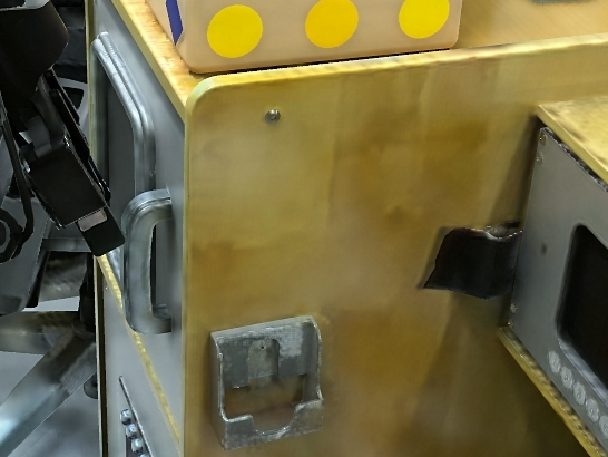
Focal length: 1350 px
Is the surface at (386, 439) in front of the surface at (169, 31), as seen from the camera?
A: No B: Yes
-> A
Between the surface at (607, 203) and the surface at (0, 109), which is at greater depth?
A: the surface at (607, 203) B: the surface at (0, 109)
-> A
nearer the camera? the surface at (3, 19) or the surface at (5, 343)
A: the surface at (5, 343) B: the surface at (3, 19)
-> B
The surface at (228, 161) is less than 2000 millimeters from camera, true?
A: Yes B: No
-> A
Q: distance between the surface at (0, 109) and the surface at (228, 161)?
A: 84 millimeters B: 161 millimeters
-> B
